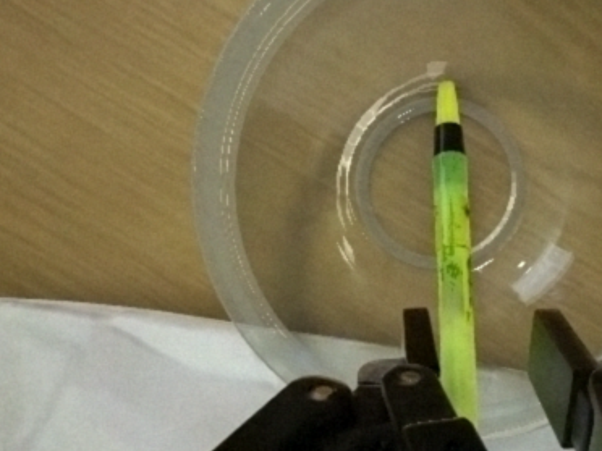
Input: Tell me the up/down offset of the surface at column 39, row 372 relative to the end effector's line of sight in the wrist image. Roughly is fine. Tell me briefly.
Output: Approximately 5 centimeters down.
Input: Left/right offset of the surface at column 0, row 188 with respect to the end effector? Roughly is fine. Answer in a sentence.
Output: I'd say 20 centimeters left.
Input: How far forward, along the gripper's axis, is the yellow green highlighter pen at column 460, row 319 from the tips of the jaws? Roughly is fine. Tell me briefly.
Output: 4 centimeters ahead.
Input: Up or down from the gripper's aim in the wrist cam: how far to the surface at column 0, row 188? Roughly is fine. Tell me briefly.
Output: About 2 centimeters up.
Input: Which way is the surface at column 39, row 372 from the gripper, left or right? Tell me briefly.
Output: Left for the surface at column 39, row 372.
